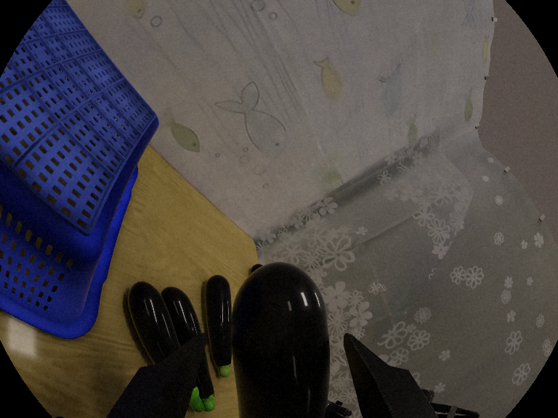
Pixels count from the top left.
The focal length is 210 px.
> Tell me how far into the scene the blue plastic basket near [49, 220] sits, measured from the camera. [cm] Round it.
6 cm.
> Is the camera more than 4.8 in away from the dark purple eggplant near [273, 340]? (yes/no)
No.
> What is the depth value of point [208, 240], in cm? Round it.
39 cm.
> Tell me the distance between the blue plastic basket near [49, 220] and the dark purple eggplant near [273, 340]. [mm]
121 mm.
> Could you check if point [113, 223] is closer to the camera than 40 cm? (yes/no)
Yes.
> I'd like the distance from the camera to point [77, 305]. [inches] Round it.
4 in.
